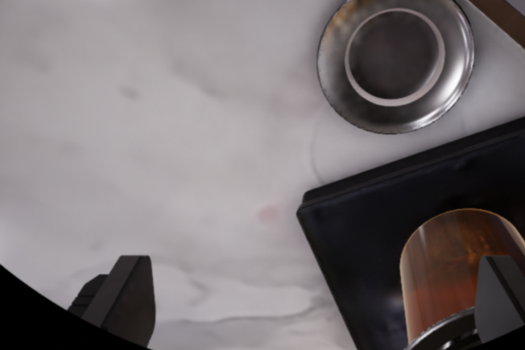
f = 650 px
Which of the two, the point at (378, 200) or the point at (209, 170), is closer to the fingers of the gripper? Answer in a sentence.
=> Relative to the fingertips, the closer of the point at (378, 200) and the point at (209, 170) is the point at (378, 200).
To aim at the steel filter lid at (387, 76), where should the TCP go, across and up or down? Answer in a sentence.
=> To face the steel filter lid at (387, 76) head-on, the hand should translate 36 mm right and 28 mm up.
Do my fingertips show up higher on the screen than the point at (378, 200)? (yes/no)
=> No.
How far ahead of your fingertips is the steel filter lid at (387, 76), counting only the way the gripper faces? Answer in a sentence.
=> Along the gripper's pointing direction, the steel filter lid at (387, 76) lies ahead of the fingertips by 151 mm.
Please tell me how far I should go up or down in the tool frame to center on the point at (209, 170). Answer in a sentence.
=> The up/down offset of the point at (209, 170) from the tool axis, in the gripper's own frame, is 22 mm down.
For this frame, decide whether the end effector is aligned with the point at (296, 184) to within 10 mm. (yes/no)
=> No.
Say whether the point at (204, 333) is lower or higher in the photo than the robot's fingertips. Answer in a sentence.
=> In the photo, the point at (204, 333) appears lower than the robot's fingertips.
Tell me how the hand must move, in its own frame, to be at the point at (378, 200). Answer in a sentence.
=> The TCP reaches the point at (378, 200) after a tool-frame translation of 32 mm right, 30 mm down and 136 mm forward.
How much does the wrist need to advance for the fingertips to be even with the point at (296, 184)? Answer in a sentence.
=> In the pointing direction, the distance still to close between the jaws and the point at (296, 184) is 160 mm.
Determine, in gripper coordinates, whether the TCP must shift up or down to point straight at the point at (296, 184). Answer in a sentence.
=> In the end effector's frame, the vertical direction toward the point at (296, 184) is down.
